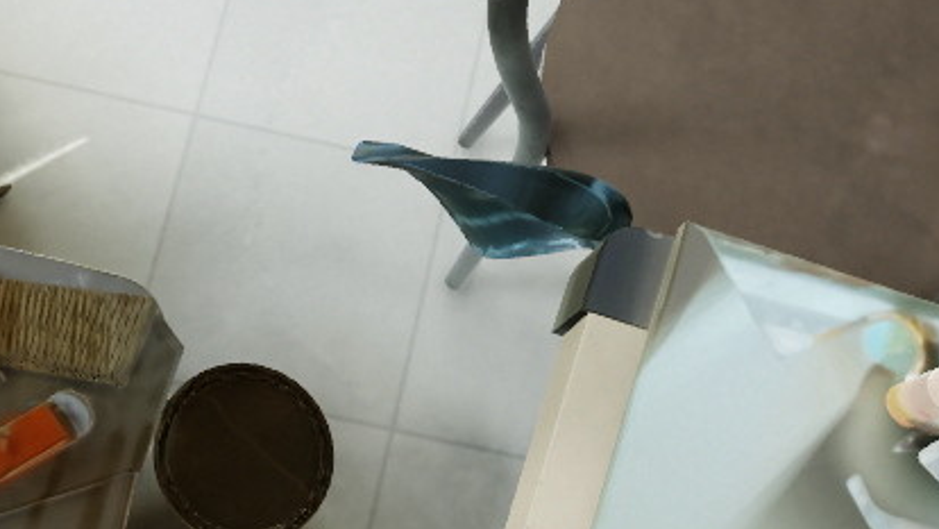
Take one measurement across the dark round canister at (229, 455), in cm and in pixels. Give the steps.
True span: about 16.4 cm
Edges: (152, 455), (333, 455)
Span in pixels = 333 - 152 = 181 px
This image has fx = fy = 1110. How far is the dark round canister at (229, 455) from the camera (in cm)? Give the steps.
Depth = focal length * true span / span in pixels = 1110 * 16.4 / 181 = 100.6 cm
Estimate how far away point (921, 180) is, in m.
0.81
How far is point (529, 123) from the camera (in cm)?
76.1
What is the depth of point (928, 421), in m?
0.40
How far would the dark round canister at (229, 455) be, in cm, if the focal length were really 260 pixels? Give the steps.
Depth = focal length * true span / span in pixels = 260 * 16.4 / 181 = 23.6 cm
